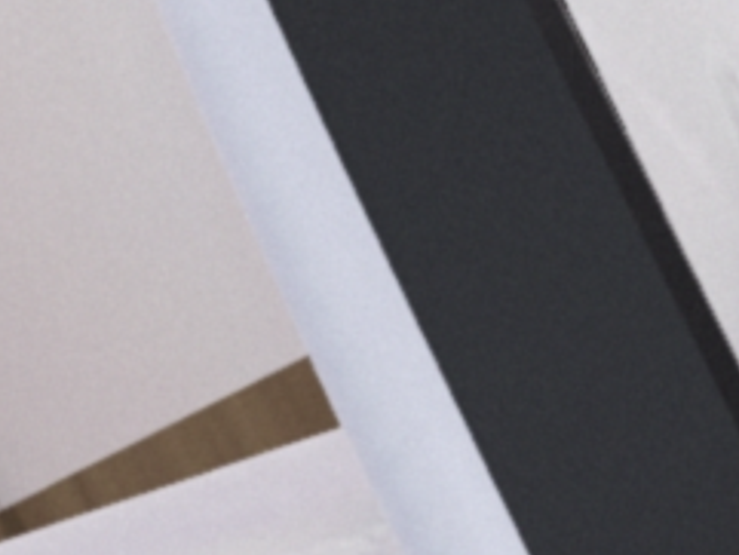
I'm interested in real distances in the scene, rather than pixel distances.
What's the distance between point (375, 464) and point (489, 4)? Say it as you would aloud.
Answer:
thirty-five millimetres
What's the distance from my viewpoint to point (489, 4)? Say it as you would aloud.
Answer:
four hundred forty-seven millimetres
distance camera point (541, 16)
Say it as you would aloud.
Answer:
four hundred forty-six millimetres
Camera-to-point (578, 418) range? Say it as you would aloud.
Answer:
four hundred thirty-two millimetres
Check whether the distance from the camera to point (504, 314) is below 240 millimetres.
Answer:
no
